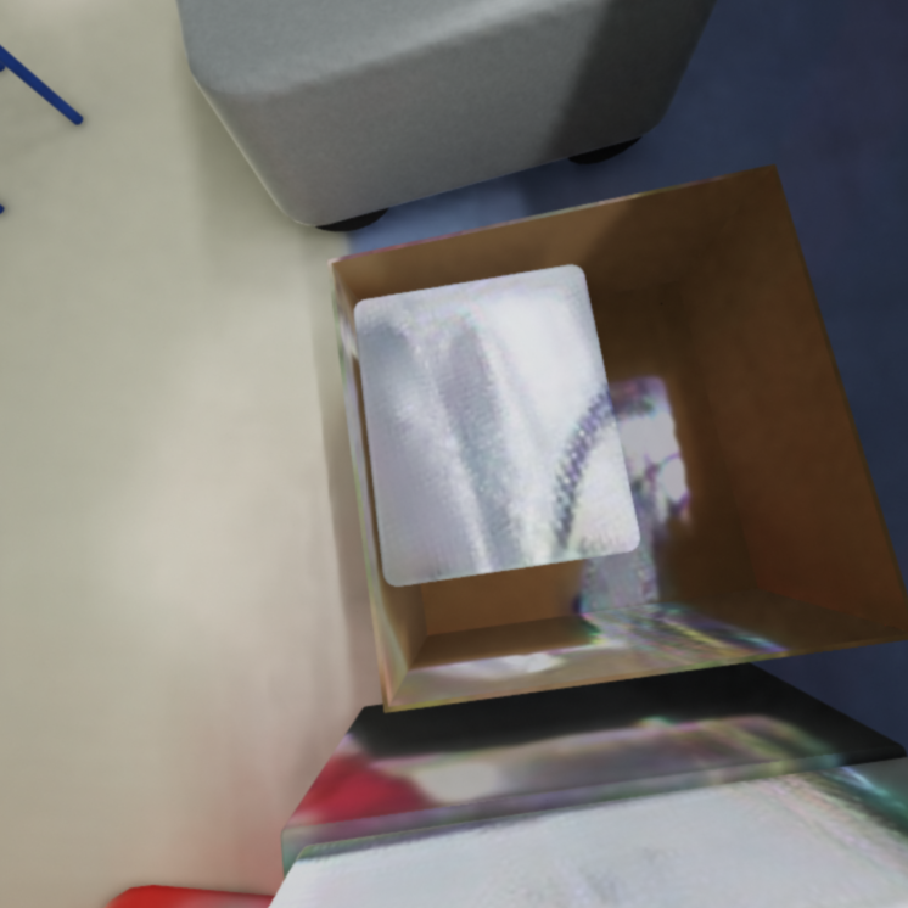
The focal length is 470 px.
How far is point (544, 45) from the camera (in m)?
0.440
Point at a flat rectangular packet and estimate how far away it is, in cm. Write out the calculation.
Location: (491, 369)
Endpoints: (469, 281), (513, 569)
Span in pixels = sqrt((513 - 469)^2 + (569 - 281)^2) = 291 px
Actual span ≈ 24.2 cm
Depth = focal length * actual span / span in pixels = 470 * 24.2 / 291 = 39.1 cm
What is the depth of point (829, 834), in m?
0.263
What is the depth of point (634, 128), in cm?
57.2
